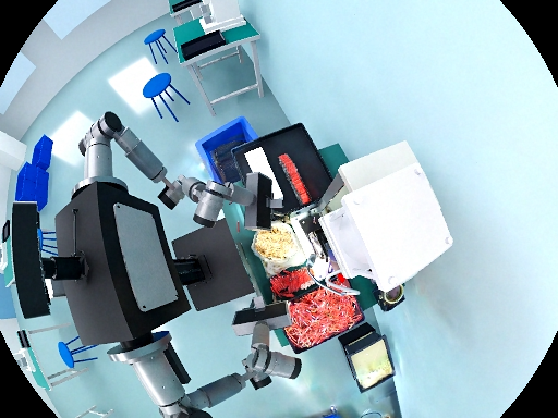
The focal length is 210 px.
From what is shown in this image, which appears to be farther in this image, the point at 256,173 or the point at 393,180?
the point at 256,173

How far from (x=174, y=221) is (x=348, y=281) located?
5.250ft

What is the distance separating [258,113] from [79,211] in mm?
1791

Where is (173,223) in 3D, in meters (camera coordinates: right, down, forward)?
(-0.897, 0.125, 1.631)

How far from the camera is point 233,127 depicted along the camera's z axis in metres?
1.52

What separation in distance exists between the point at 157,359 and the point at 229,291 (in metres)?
0.93

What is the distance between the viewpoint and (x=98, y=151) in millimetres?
366

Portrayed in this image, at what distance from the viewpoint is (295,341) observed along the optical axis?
2.450ft

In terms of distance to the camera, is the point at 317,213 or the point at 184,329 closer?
the point at 317,213

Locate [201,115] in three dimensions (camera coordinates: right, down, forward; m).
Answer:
(-0.772, -0.924, 1.840)

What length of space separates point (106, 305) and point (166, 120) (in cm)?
215.8

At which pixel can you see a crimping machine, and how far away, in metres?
(401, 223), 0.225 metres

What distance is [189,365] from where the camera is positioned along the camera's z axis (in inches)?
54.03

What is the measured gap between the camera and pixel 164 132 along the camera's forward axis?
71.92 inches

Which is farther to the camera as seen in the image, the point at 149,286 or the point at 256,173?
the point at 256,173

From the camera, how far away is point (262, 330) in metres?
0.45

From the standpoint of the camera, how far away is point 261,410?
1.26m

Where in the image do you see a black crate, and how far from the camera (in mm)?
(349, 337), 1301 mm

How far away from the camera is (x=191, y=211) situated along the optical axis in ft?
5.40
